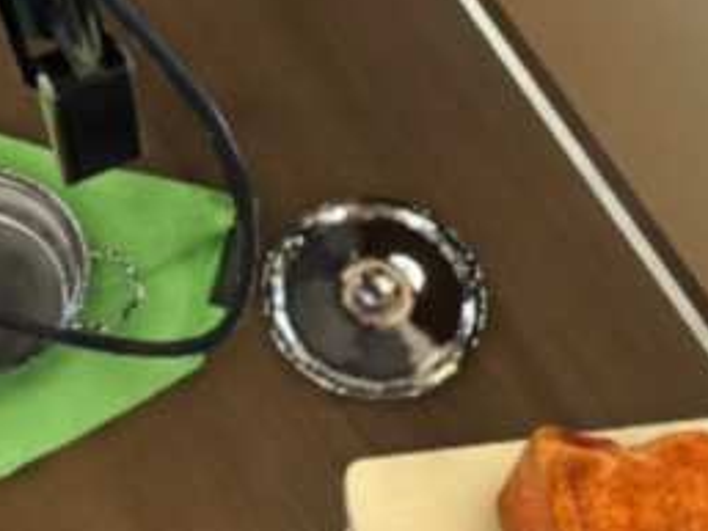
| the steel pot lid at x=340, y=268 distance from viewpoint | 85.8 cm |
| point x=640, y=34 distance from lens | 78.0 cm |
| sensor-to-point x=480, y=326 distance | 85.4 cm |
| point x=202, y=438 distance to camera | 81.9 cm |
